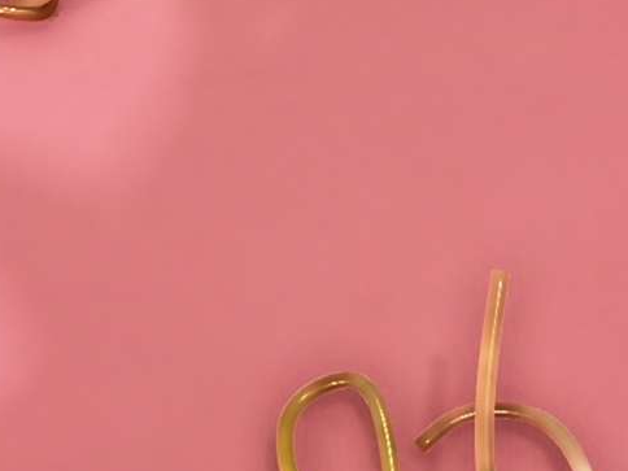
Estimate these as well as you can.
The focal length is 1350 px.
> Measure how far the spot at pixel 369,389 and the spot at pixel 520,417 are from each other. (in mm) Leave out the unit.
16
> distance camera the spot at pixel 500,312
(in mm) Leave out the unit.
129
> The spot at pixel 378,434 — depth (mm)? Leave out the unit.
141
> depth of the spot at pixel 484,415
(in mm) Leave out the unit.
127
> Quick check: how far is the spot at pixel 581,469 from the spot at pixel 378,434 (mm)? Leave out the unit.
21
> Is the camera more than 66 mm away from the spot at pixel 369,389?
Yep.
